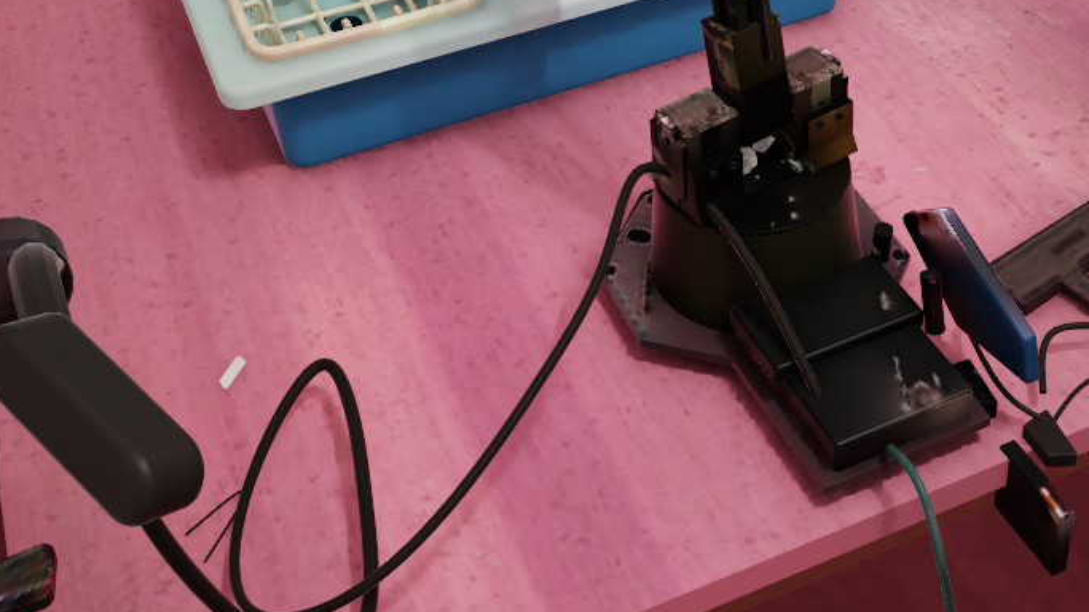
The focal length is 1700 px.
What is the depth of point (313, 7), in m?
1.091
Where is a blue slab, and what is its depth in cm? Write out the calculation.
Position in the image: (943, 279)
Edges: (904, 215), (1000, 363)
Apparent size = sqrt((1000 - 904)^2 + (363 - 215)^2) = 176 px
Physical size ≈ 9.2 cm
Depth = focal length * physical size / apparent size = 1700 * 9.2 / 176 = 88.9 cm
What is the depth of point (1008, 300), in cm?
80.6
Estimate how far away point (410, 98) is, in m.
1.015
